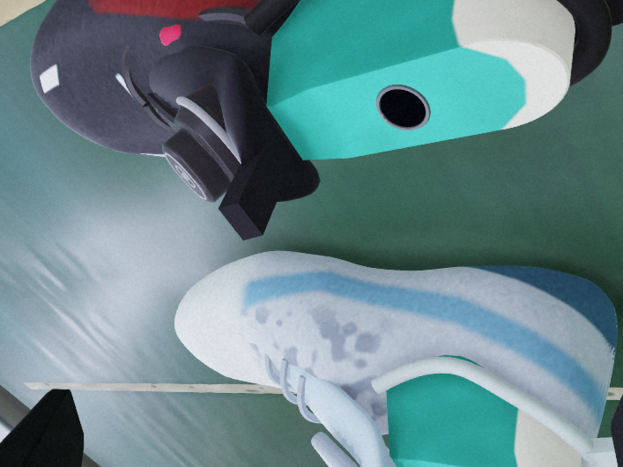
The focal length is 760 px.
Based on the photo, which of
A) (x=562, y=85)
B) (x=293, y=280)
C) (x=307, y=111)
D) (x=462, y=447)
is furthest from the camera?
(x=293, y=280)

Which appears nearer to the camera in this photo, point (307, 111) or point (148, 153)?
point (307, 111)

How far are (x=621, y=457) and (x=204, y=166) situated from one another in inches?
5.02

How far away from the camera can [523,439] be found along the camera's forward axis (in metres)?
0.302

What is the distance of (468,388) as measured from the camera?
1.066 feet

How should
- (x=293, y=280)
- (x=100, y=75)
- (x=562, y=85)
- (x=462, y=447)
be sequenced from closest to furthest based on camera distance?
(x=562, y=85) → (x=100, y=75) → (x=462, y=447) → (x=293, y=280)

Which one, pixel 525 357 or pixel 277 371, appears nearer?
pixel 525 357

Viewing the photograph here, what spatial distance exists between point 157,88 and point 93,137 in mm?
64

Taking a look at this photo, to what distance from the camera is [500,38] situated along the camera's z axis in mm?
159

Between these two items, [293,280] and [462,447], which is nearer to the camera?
[462,447]

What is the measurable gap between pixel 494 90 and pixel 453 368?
0.180 metres

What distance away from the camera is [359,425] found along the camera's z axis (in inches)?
13.15

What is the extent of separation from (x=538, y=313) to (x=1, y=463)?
0.858 feet

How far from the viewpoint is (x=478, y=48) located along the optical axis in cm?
16.3

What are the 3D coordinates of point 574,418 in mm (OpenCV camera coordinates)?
(104, 73, 303)

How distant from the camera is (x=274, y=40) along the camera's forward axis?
219 mm

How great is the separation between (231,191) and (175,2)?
0.088 m

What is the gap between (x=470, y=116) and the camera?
177 millimetres

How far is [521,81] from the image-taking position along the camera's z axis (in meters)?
0.165

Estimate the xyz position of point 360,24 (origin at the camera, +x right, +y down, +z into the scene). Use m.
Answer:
(0.012, -0.052, 0.191)

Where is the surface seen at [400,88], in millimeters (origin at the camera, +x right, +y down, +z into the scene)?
(21, -34, 178)

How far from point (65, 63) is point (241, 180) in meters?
0.144

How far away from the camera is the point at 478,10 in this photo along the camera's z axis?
0.551 feet
